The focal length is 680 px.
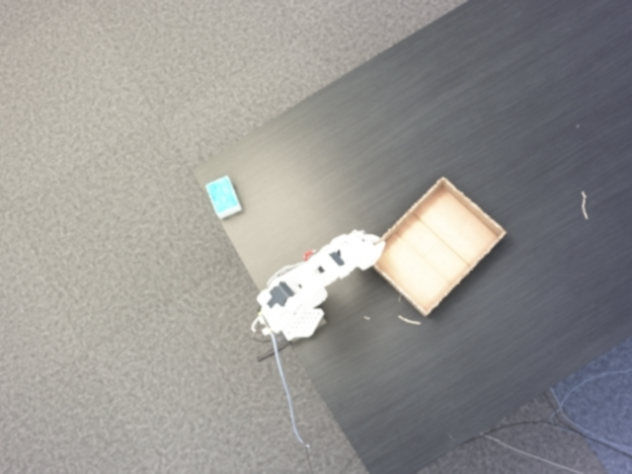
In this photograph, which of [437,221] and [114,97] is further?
[114,97]

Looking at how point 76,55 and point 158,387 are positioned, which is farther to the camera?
point 76,55

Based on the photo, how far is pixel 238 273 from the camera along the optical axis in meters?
1.88

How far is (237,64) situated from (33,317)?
937 millimetres

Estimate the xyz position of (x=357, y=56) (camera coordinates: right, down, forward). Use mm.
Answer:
(123, -530, 2000)

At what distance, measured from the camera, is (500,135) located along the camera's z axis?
4.693ft

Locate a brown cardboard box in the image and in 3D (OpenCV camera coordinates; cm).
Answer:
[410, 258], at (19.1, 4.3, 137.8)

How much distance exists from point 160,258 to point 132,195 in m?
0.21

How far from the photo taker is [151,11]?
2102 millimetres

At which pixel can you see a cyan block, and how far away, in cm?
(221, 193), 142.5 cm

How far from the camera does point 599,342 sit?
4.305 ft

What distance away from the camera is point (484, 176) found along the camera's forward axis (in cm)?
141.3

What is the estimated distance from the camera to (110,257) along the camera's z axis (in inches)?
75.65

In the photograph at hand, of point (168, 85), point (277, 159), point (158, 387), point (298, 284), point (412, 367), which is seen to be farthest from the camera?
point (168, 85)

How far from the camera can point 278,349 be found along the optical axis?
1.49m

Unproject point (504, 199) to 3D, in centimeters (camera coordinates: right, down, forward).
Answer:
(38.6, -7.6, 139.7)

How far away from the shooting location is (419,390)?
1321mm

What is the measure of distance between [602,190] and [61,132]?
1.51 meters

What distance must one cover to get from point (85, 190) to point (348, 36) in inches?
35.29
